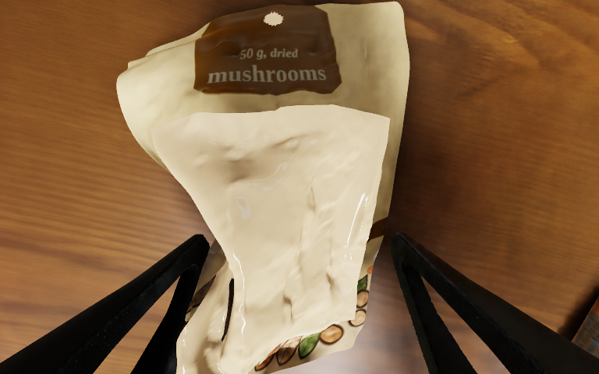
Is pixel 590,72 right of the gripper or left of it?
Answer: Right.
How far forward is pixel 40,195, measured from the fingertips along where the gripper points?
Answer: 3.4 centimeters.
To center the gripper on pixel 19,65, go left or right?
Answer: Left.
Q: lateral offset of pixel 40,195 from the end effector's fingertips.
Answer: 18.2 centimeters to the left.
